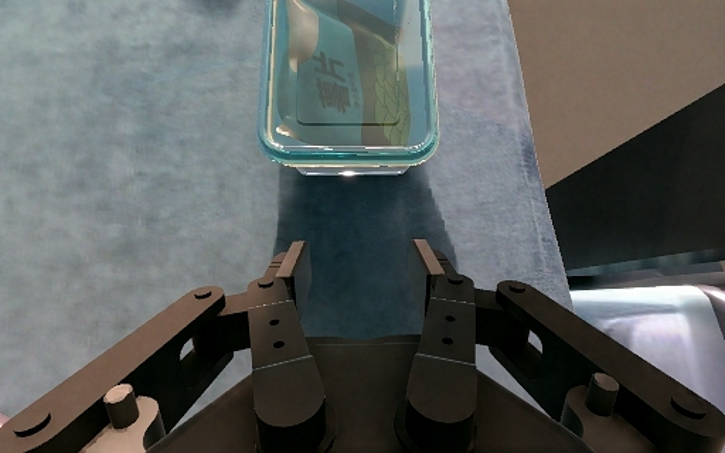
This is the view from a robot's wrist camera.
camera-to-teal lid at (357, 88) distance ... 21.3 cm
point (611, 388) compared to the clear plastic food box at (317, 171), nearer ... point (611, 388)
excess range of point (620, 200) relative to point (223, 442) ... 35.7 cm
